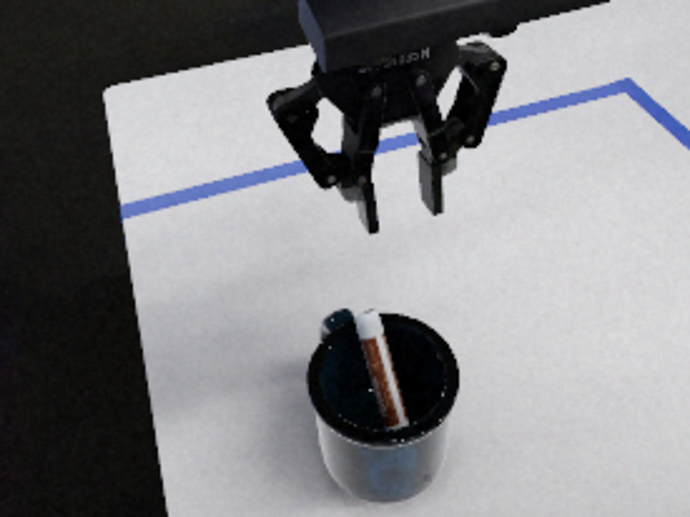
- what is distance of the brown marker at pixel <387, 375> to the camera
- 54.1 cm
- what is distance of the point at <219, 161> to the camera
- 83.1 cm
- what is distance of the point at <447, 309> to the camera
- 67.6 cm
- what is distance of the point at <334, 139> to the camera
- 84.9 cm
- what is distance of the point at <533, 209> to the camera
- 75.7 cm
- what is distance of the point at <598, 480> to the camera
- 56.6 cm
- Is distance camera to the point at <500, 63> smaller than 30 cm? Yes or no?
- no
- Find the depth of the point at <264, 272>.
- 71.7 cm
